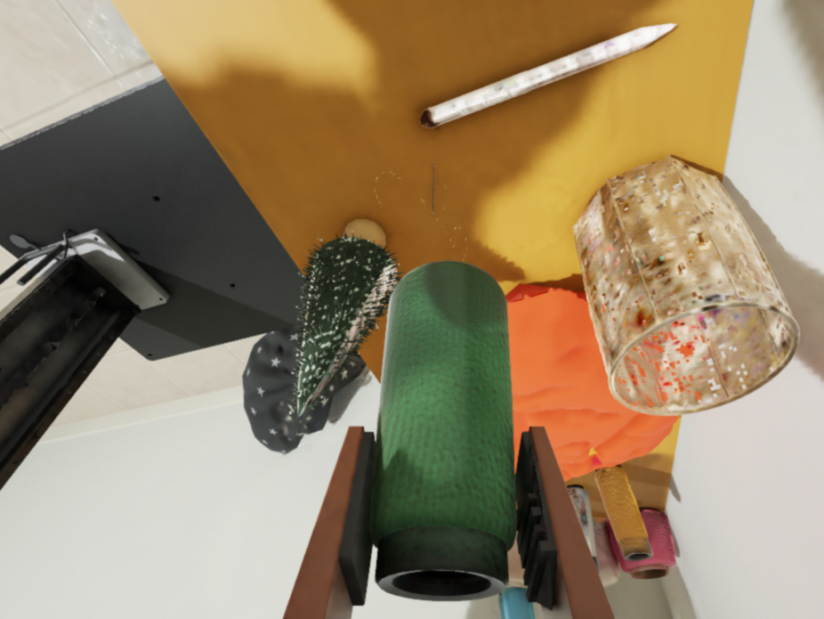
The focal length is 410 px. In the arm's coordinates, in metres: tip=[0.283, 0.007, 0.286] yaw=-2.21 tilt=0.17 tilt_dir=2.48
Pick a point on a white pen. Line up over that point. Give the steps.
White pen: at (615, 47)
Where the gripper would land: (445, 174)
Error right in the image ≈ 0.085 m
Error up in the image ≈ 0.068 m
Image right, in the arm's axes = (cos(yaw), sin(yaw)) = (cos(-2.21), sin(-2.21)) = (-0.597, -0.803)
Image up, in the arm's axes = (-sin(yaw), cos(yaw)) = (0.803, -0.597)
Move = error right × image right + error up × image up = 0.085 × (-0.597, -0.803) + 0.068 × (0.803, -0.597) = (0.004, -0.109) m
Target = tip + move = (0.283, 0.007) + (0.004, -0.109) = (0.287, -0.102) m
Length of the move = √(0.004² + (-0.109)²) = 0.109 m
Lined up already (within 0.02 m)? 0.109 ≥ 0.02, so no
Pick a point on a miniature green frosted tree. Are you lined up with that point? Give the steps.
Miniature green frosted tree: at (359, 268)
Where the gripper would land: (445, 174)
Error right in the image ≈ -0.049 m
Error up in the image ≈ -0.026 m
Image right, in the arm's axes = (cos(yaw), sin(yaw)) = (cos(-2.21), sin(-2.21)) = (-0.597, -0.803)
Image up, in the arm's axes = (-sin(yaw), cos(yaw)) = (0.803, -0.597)
Move = error right × image right + error up × image up = -0.049 × (-0.597, -0.803) + (-0.026) × (0.803, -0.597) = (0.008, 0.055) m
Target = tip + move = (0.283, 0.007) + (0.008, 0.055) = (0.291, 0.062) m
Length of the move = √(0.008² + 0.055²) = 0.056 m
Lined up (within 0.02 m)? 0.056 ≥ 0.02, so no
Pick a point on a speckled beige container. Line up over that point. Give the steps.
Speckled beige container: at (650, 218)
Where the gripper would land: (445, 174)
Error right in the image ≈ 0.110 m
Error up in the image ≈ 0.001 m
Image right, in the arm's axes = (cos(yaw), sin(yaw)) = (cos(-2.21), sin(-2.21)) = (-0.597, -0.803)
Image up, in the arm's axes = (-sin(yaw), cos(yaw)) = (0.803, -0.597)
Move = error right × image right + error up × image up = 0.110 × (-0.597, -0.803) + 0.001 × (0.803, -0.597) = (-0.065, -0.089) m
Target = tip + move = (0.283, 0.007) + (-0.065, -0.089) = (0.218, -0.082) m
Length of the move = √((-0.065)² + (-0.089)²) = 0.110 m
Lined up already (within 0.02 m)? 0.110 ≥ 0.02, so no
